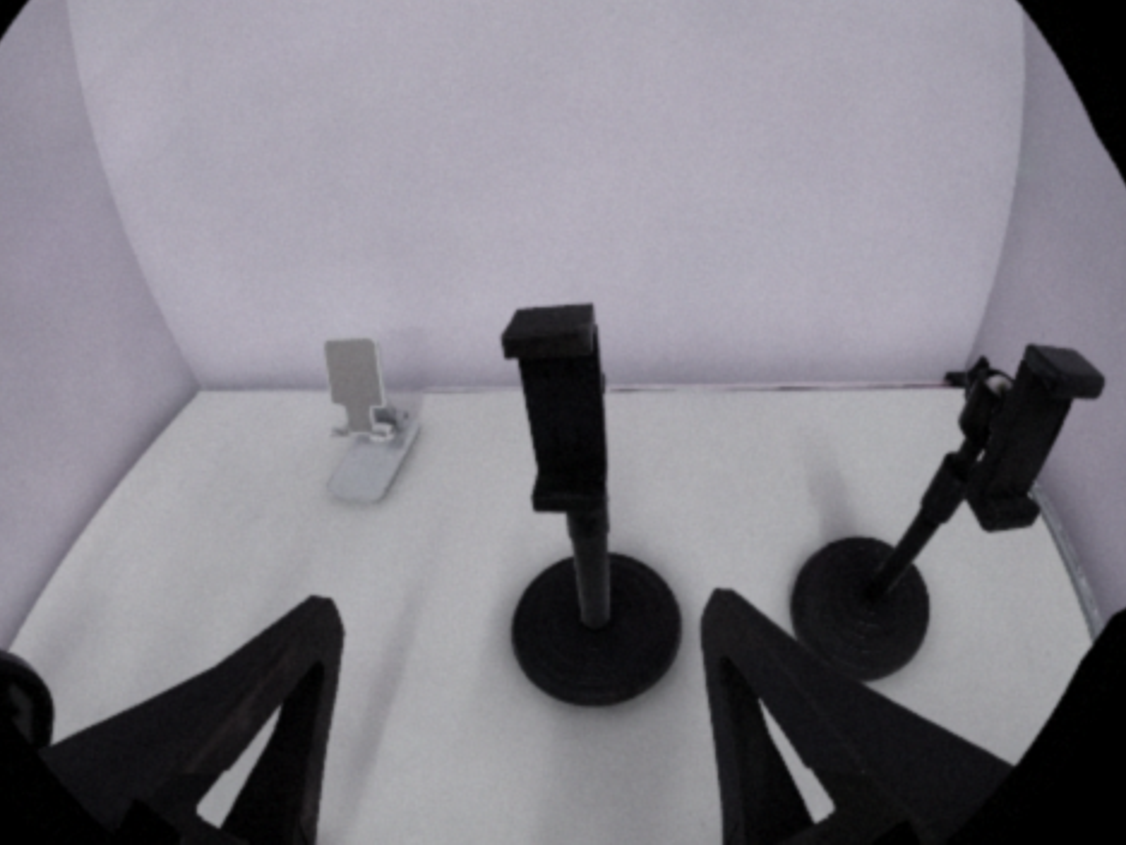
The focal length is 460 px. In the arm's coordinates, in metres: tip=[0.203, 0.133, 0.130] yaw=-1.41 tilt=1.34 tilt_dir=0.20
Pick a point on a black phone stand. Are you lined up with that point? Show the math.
Black phone stand: at (618, 642)
Where the gripper would land if lowered straight down: (574, 746)
Offset right in the picture ≈ 0.031 m
Offset up in the picture ≈ 0.062 m
Picture right, in the arm's axes = (cos(yaw), sin(yaw)) = (cos(-1.41), sin(-1.41)) = (0.160, -0.987)
Picture up, in the arm's axes = (-sin(yaw), cos(yaw)) = (0.987, 0.160)
Move = offset right * picture right + offset up * picture up = 0.031 * (0.160, -0.987) + 0.062 * (0.987, 0.160) = (0.066, -0.021) m
Target = tip + move = (0.203, 0.133) + (0.066, -0.021) = (0.269, 0.112) m
Length of the move = sqrt(0.066^2 + (-0.021)^2) = 0.069 m
Lined up (within 0.02 m)? 0.069 >= 0.02, so no
